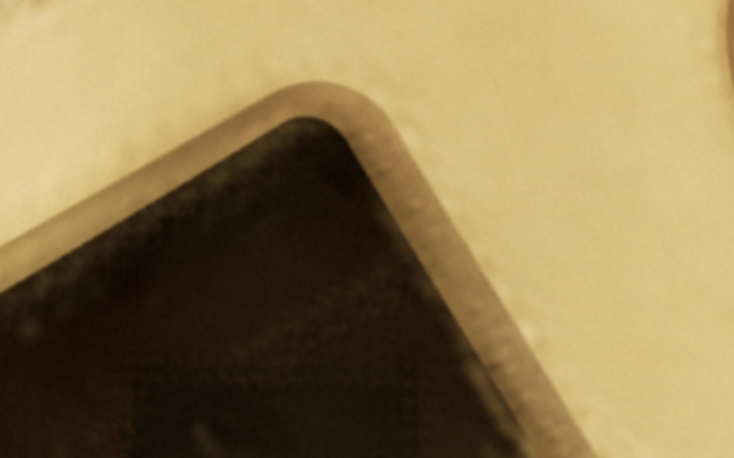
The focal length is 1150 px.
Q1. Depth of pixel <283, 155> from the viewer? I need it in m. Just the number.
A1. 0.188

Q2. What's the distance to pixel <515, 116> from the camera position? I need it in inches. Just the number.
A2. 7.7

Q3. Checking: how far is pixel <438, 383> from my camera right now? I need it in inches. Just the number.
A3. 7.3

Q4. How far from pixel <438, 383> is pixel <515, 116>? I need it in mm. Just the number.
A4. 47

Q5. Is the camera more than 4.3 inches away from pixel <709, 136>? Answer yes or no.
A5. Yes.

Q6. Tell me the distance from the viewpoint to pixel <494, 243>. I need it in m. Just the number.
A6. 0.193

